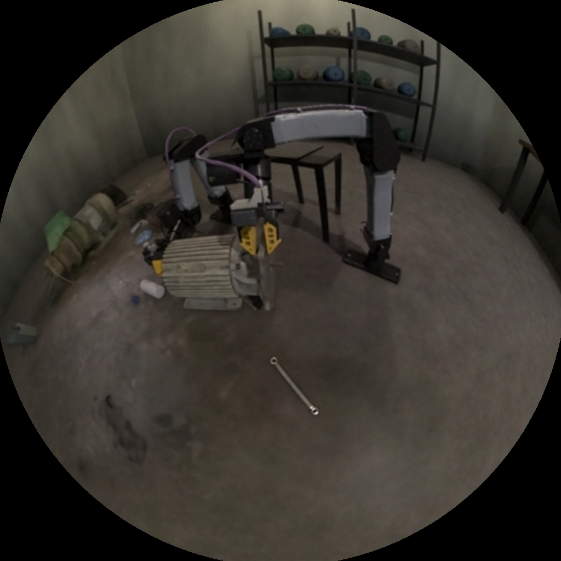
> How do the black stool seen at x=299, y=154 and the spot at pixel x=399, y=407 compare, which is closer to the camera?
spot at pixel x=399, y=407
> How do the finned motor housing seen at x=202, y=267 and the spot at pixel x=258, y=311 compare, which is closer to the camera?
finned motor housing seen at x=202, y=267
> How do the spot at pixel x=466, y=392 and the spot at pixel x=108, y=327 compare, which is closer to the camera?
spot at pixel x=466, y=392
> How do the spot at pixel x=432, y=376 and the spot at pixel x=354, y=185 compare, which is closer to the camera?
spot at pixel x=432, y=376
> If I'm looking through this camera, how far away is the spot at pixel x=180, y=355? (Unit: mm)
449
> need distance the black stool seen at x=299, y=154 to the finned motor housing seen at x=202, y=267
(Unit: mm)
394
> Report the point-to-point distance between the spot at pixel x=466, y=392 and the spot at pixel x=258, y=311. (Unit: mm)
655
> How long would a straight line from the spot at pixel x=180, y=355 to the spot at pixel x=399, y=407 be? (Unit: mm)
562
